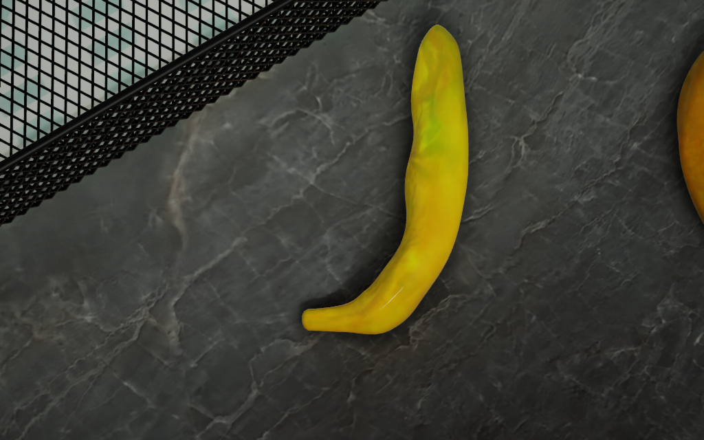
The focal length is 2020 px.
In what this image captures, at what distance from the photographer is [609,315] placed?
114.3 cm

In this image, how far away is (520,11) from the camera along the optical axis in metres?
1.199

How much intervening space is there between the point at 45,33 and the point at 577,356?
0.347 metres

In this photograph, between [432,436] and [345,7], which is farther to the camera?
[432,436]

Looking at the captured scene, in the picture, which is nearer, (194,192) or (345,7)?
(345,7)

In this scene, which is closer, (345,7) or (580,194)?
(345,7)

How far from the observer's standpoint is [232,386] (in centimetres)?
114.1

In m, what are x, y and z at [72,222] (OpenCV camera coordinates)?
(-0.163, 0.001, 1.173)

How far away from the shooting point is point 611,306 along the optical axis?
1145 millimetres

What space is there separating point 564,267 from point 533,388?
0.238 ft

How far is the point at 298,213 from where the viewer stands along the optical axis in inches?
46.00

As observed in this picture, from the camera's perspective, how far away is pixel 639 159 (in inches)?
46.05

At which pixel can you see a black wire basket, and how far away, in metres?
[152, 78], 0.757 metres

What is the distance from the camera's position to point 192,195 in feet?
3.852

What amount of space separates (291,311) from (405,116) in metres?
0.135

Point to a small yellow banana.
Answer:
(435,170)

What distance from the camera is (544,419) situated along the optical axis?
112.8 cm

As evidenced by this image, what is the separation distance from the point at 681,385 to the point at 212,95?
16.27 inches

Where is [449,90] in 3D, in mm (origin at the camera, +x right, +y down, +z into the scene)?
(55, -74, 1149)
